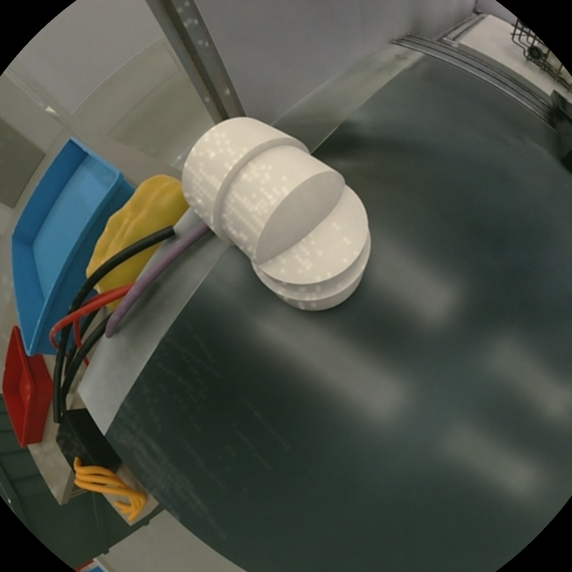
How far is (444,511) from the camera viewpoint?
0.067 m

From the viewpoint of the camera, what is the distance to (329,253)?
0.069 meters

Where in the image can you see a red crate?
[25,377]

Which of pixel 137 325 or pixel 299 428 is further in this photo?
pixel 137 325

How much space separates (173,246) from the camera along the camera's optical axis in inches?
4.57

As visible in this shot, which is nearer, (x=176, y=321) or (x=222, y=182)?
(x=222, y=182)

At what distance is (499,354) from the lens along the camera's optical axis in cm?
8.3

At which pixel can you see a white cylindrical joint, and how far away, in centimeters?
(239,192), 6.5 centimeters

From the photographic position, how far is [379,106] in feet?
0.430

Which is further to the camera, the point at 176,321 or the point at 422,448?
the point at 176,321

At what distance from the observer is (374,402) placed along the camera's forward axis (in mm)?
92

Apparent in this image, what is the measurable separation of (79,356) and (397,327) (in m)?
0.191

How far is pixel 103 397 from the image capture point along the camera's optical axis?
117 millimetres

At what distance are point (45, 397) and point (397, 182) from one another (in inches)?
16.30

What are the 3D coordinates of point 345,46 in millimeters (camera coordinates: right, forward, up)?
(50, 132, 203)

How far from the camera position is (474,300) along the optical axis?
0.092m

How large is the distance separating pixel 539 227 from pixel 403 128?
0.359 feet

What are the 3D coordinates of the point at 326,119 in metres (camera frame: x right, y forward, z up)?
(0.027, 0.134, 0.110)

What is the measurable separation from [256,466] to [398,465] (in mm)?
66
